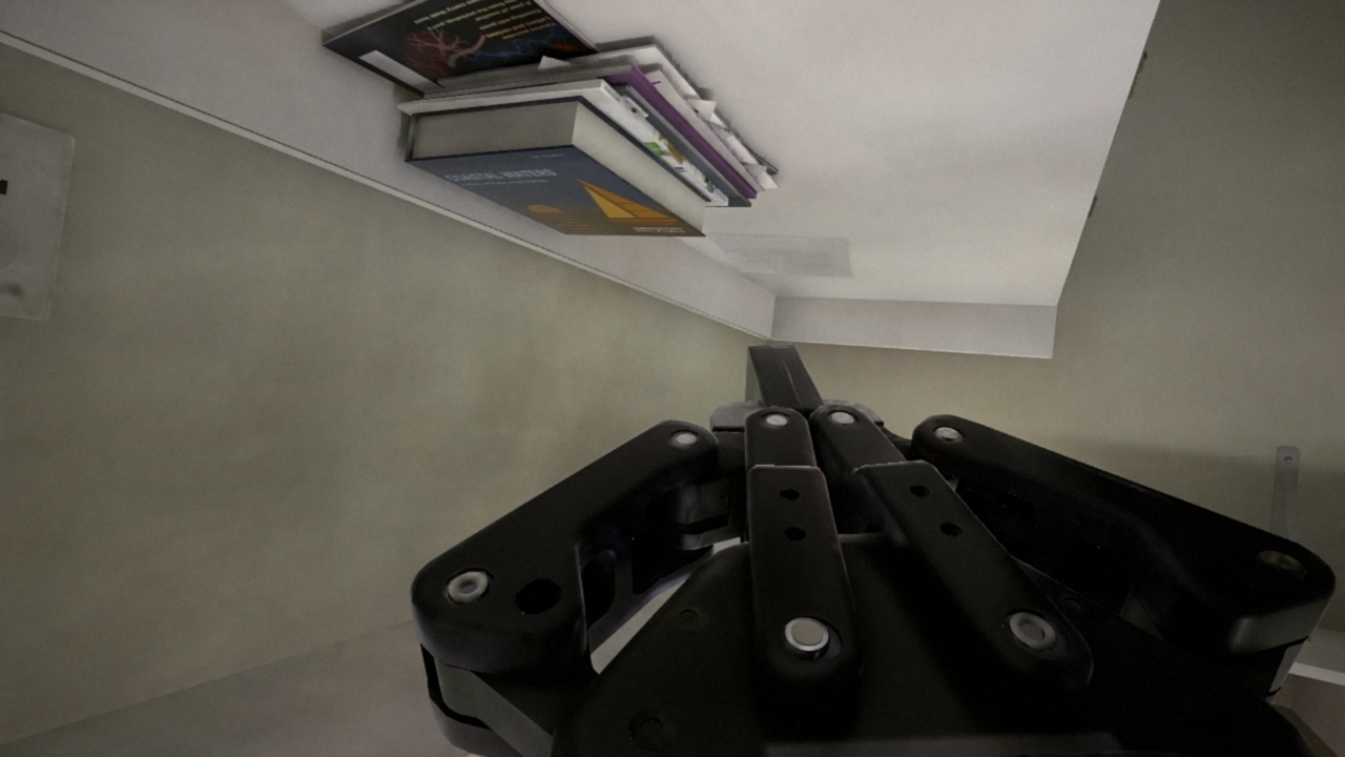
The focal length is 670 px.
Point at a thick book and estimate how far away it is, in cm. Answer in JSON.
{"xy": [592, 195], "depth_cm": 62.9}
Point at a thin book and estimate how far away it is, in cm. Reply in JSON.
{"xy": [594, 87], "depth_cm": 50.3}
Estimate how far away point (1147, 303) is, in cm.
126.4
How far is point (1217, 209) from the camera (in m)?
1.227
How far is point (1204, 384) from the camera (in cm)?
121.5
